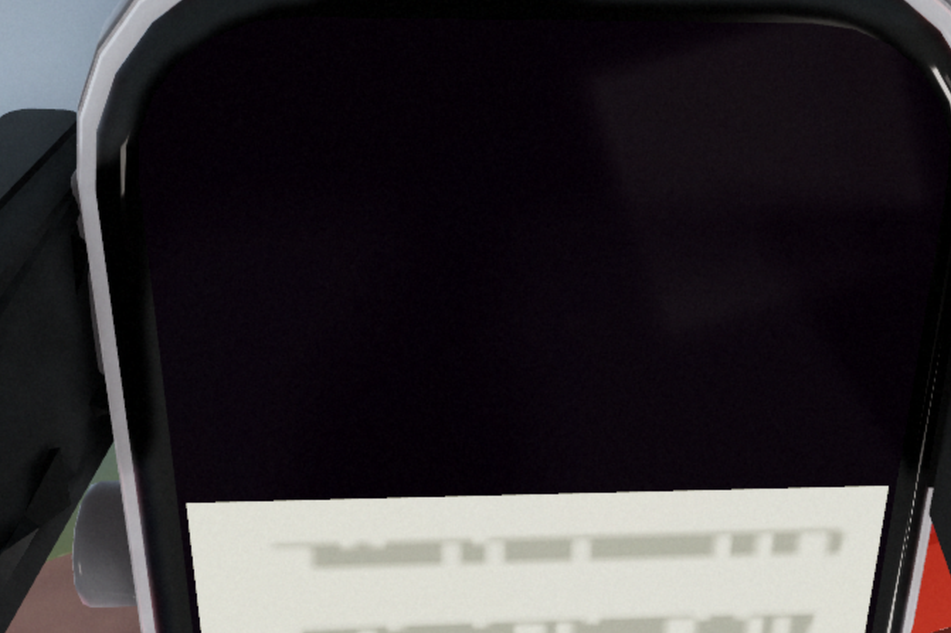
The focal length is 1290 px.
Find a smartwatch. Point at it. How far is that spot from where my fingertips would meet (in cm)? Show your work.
Where the fingertips would meet: pixel (542, 272), depth ≈ 6.8 cm
Smartwatch: pixel (505, 176), depth ≈ 5.6 cm
Forward = object depth - fingertip depth = 5.6 - 6.8 = -1.2 cm
Right of the fingertips ≈ -0.1 cm
Down from the fingertips ≈ -0.5 cm
Distance = √(forward² + right² + down²) = √((-1.2)² + (-0.1)² + (-0.5)²) = 1.3 cm
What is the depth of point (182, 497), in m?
0.061
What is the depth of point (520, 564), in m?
0.064
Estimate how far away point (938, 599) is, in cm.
12.8
